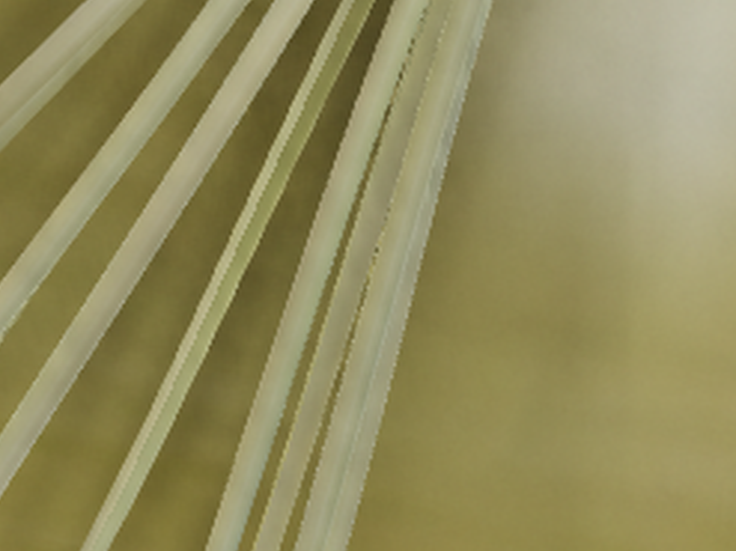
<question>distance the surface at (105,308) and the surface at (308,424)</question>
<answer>3.9 cm</answer>
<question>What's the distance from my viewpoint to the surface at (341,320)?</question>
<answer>18.6 cm</answer>
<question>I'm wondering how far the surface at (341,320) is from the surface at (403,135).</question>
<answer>1.9 cm</answer>
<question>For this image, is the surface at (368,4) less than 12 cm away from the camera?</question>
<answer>nope</answer>
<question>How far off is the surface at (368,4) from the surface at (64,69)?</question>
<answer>2.5 cm</answer>
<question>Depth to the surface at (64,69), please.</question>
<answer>16.9 cm</answer>
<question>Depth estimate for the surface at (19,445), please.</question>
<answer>15.8 cm</answer>
